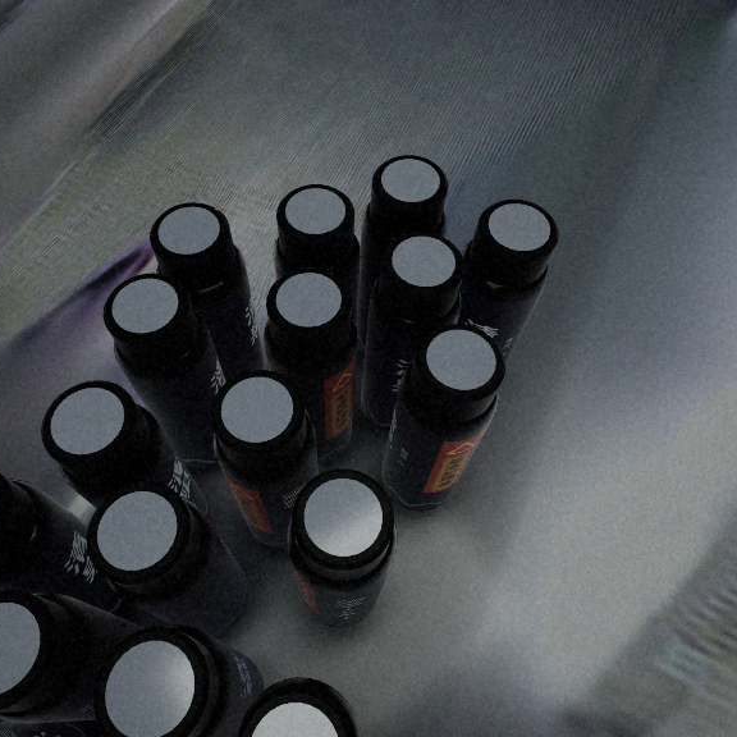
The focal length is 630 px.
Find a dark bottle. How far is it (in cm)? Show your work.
Location: (330, 575)
Endpoints: (287, 548), (396, 548)
Size in the image = 396 - 287 = 109 px
Physical size ≈ 3.2 cm
Depth = focal length * physical size / size in the image = 630 * 3.2 / 109 = 18.5 cm
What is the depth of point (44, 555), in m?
0.186
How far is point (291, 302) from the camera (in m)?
0.200
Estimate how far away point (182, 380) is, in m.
0.215
